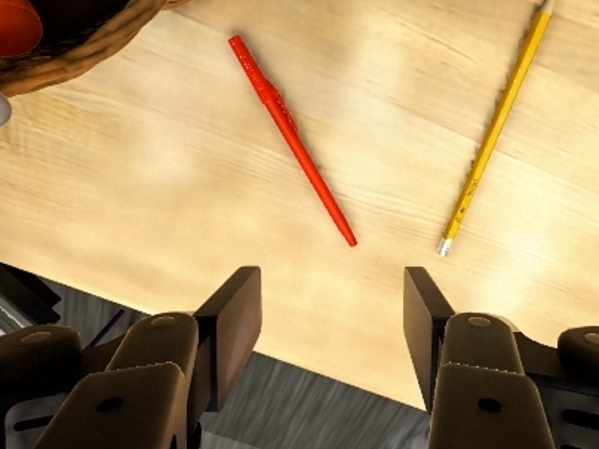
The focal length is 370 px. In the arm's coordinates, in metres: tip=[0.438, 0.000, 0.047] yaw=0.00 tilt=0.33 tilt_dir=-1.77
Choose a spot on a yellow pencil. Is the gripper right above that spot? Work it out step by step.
Yellow pencil: pixel (528, 45)
Spot straight below the gripper: (354, 156)
Error right in the image ≈ 0.094 m
Error up in the image ≈ 0.068 m
Image right, in the arm's axes = (cos(yaw), sin(yaw)) = (cos(0.00), sin(0.00)) = (1.000, 0.000)
Image up, in the arm's axes = (-sin(yaw), cos(yaw)) = (0.000, 1.000)
Move = error right × image right + error up × image up = 0.094 × (1.000, 0.000) + 0.068 × (0.000, 1.000) = (0.094, 0.068) m
New position = tip + move = (0.438, 0.000) + (0.094, 0.068) = (0.532, 0.068) m
Distance to move = √(0.094² + 0.068²) = 0.116 m
Lined up (within 0.02 m)? 0.116 ≥ 0.02, so no
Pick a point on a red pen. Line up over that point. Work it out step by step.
Red pen: pixel (283, 128)
Spot straight below the gripper: (354, 156)
Error right in the image ≈ -0.043 m
Error up in the image ≈ 0.020 m
Image right, in the arm's axes = (cos(yaw), sin(yaw)) = (cos(0.00), sin(0.00)) = (1.000, 0.000)
Image up, in the arm's axes = (-sin(yaw), cos(yaw)) = (0.000, 1.000)
Move = error right × image right + error up × image up = -0.043 × (1.000, 0.000) + 0.020 × (0.000, 1.000) = (-0.043, 0.020) m
New position = tip + move = (0.438, 0.000) + (-0.043, 0.020) = (0.395, 0.020) m
Distance to move = √((-0.043)² + 0.020²) = 0.047 m
Lined up before moving (within 0.02 m)? 0.047 ≥ 0.02, so no
